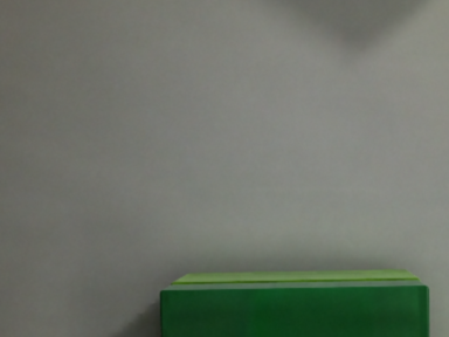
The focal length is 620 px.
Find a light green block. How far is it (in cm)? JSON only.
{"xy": [403, 274], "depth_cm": 15.5}
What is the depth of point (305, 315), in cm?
13.7
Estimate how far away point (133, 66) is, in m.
0.17
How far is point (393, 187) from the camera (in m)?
0.17
